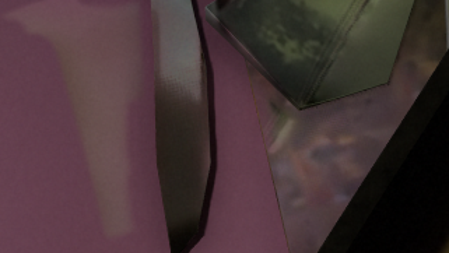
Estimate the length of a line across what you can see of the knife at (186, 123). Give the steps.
Actual span ≈ 1.5 cm
Opposite edges: (155, 125), (208, 123)
Span in pixels = √((208 - 155)² + (125 - 123)²) = 53 px
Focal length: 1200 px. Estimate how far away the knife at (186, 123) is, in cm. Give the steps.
Distance from the camera = focal length × actual span / span in pixels = 1200 × 1.5 / 53 = 34.0 cm
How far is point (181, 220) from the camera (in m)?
0.33
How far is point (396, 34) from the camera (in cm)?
34.1
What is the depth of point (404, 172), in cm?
28.9
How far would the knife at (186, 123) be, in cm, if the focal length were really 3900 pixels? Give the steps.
Distance from the camera = focal length × actual span / span in pixels = 3900 × 1.5 / 53 = 110.4 cm
